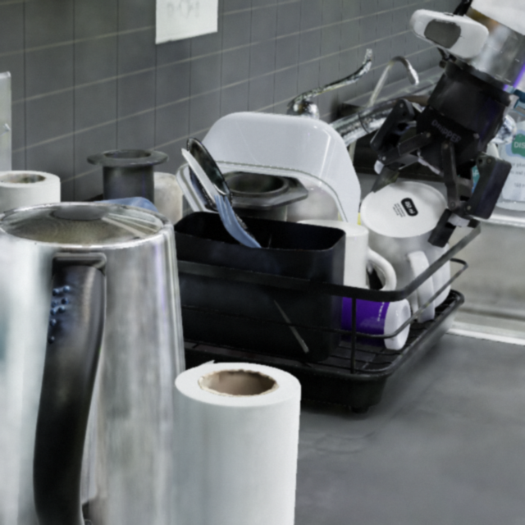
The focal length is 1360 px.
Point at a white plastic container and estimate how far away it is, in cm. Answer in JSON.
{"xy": [287, 143], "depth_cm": 133.3}
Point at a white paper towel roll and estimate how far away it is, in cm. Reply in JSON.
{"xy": [253, 431], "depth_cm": 66.9}
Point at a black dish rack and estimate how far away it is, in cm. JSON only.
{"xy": [280, 283], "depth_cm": 117.4}
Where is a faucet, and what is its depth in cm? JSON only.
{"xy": [304, 105], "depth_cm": 171.9}
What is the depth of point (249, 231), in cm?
120.9
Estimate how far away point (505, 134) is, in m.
1.626
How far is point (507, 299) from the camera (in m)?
1.939
